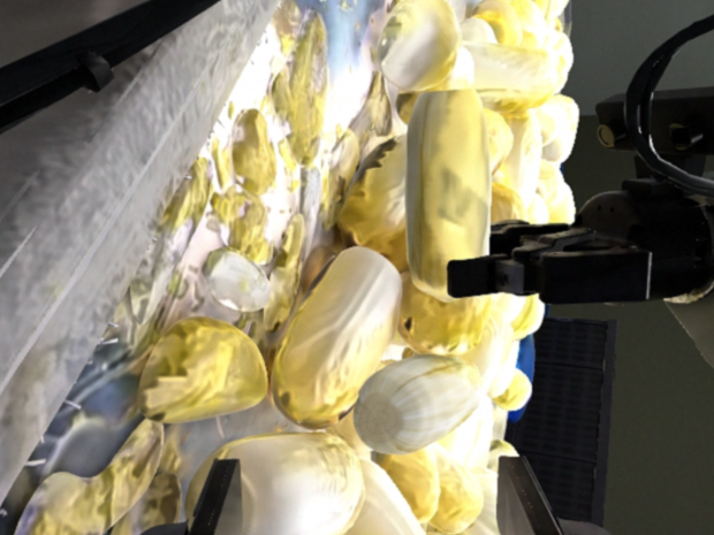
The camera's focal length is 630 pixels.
**Question:** So which is further, the spot at pixel x=32, y=5 or the spot at pixel x=121, y=25? Tell me briefly.
**Answer:** the spot at pixel x=32, y=5

**Question:** So which is further, the spot at pixel x=61, y=97 or the pale yellow rounded cylinder at pixel x=449, y=139? Tell me briefly.
**Answer:** the pale yellow rounded cylinder at pixel x=449, y=139

**Question:** Say whether the spot at pixel x=416, y=105 is located less than 90cm from the camera that shot this. True or false?
**Answer:** True.

**Question:** Estimate how far the pale yellow rounded cylinder at pixel x=449, y=139 lies from the spot at pixel x=455, y=229 in the physical scene. Answer in a sentence.
**Answer:** I'd say 4.9cm.

**Question:** Where along the depth axis is the spot at pixel x=455, y=229, counting from the camera? Answer in a sentence.
**Answer:** The depth is 34.9cm.

